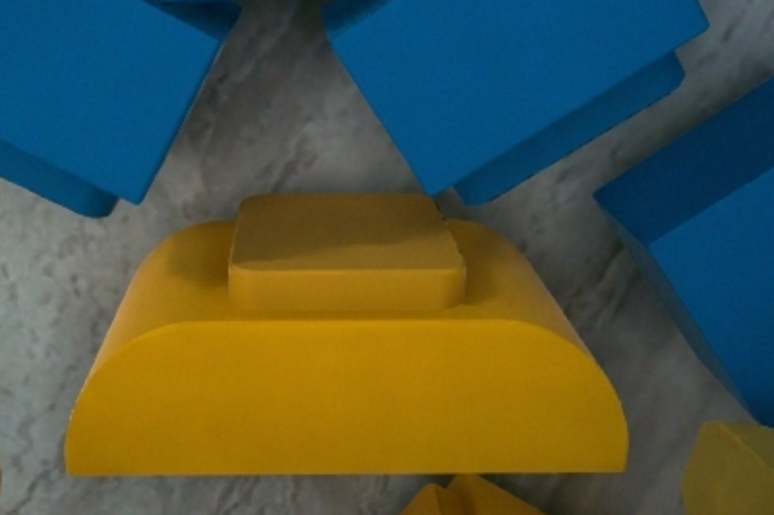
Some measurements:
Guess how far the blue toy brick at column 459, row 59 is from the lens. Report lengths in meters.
Somewhere near 0.079 meters.
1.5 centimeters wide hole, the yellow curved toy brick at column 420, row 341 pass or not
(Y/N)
N
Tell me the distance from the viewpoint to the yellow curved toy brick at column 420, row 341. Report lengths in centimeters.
The camera is 8.8 centimeters from the yellow curved toy brick at column 420, row 341.
